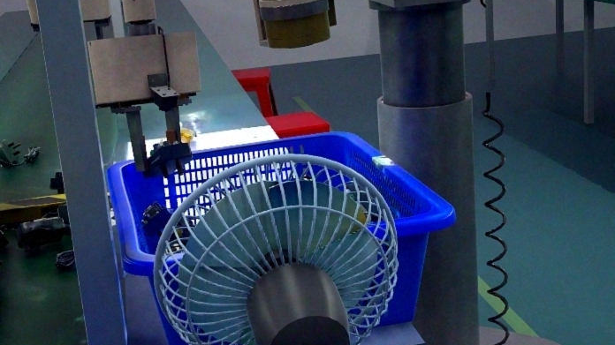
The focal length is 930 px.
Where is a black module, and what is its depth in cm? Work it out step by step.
Pixel: (174, 161)
Endpoints: (147, 159), (192, 159)
Apparent span = 192 - 147 = 45 px
Real span ≈ 5.9 cm
Distance = focal length × real span / apparent span = 930 × 5.9 / 45 = 121.9 cm
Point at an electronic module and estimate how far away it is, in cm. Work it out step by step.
Pixel: (24, 234)
Endpoints: (16, 240), (65, 228)
Apparent span = √((65 - 16)² + (240 - 228)²) = 50 px
Real span ≈ 7.9 cm
Distance = focal length × real span / apparent span = 930 × 7.9 / 50 = 146.9 cm
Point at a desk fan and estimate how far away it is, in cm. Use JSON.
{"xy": [289, 268], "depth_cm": 84.6}
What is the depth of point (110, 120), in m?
2.456
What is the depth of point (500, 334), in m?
1.948
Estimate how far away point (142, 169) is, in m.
1.244
